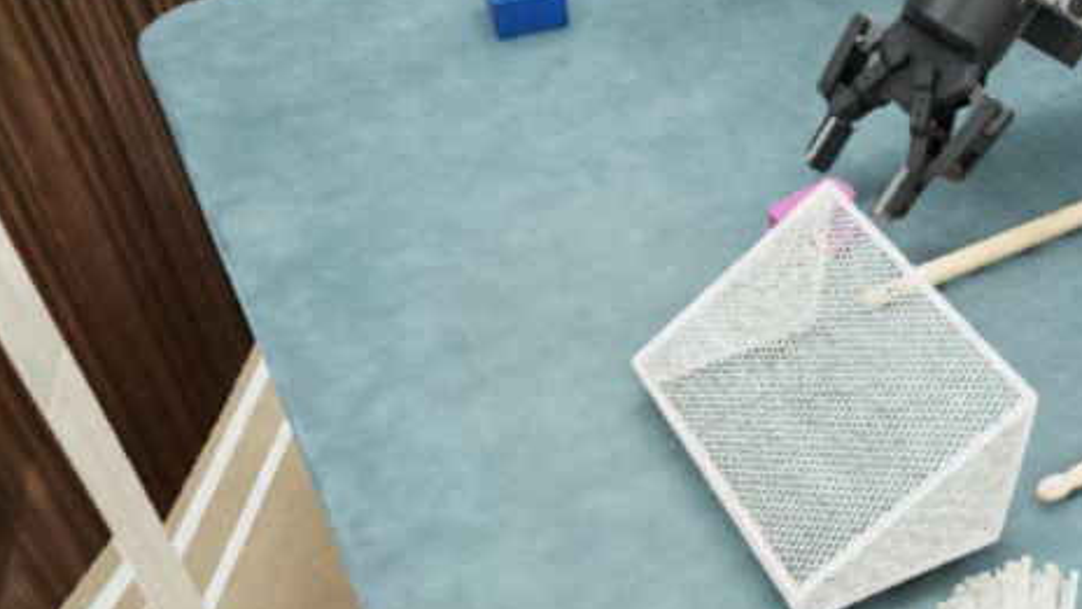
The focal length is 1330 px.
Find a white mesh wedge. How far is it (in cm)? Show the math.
Position in the image: (717, 295)
Edges: (712, 284), (961, 555)
Apparent span = sqrt((961 - 712)^2 + (555 - 284)^2) = 368 px
True span ≈ 21.5 cm
Depth = focal length * true span / apparent span = 1330 * 21.5 / 368 = 77.7 cm
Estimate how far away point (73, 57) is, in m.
1.205
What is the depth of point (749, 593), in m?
0.733
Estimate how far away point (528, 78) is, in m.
1.094
